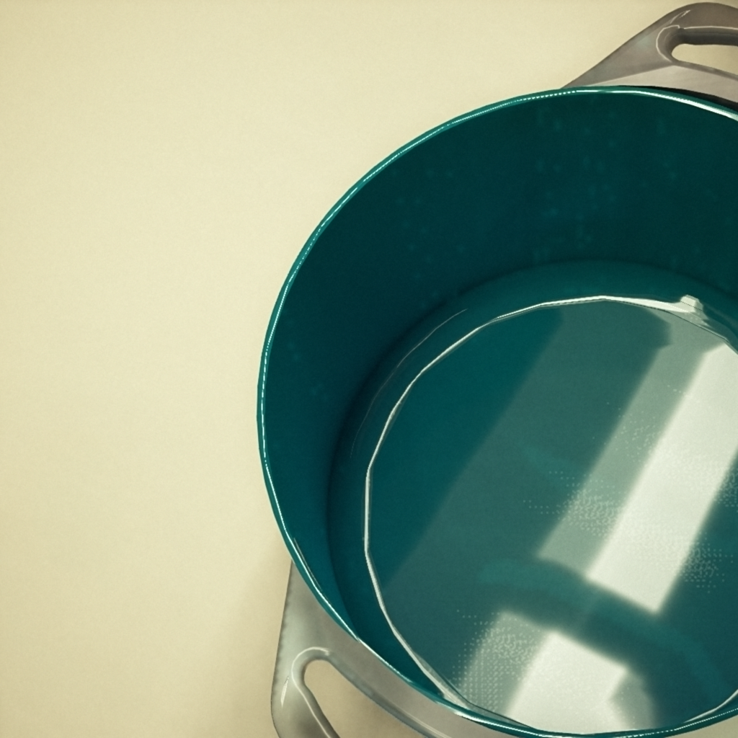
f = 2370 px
Q: Taking depth into account, what's the distance between the point at (702, 656) and the point at (563, 219)?
[A] 21 millimeters
[B] 88 millimeters
[C] 10 millimeters
[D] 43 millimeters
A: [B] 88 millimeters
Q: Taking depth into account, what's the distance between the point at (78, 188) and the point at (656, 393)?
[A] 128 millimeters
[B] 255 millimeters
[C] 64 millimeters
[D] 507 millimeters
A: [A] 128 millimeters
Q: Taking depth into account, what's the distance between the point at (107, 249) and the point at (632, 599)?
[A] 285 millimeters
[B] 131 millimeters
A: [B] 131 millimeters
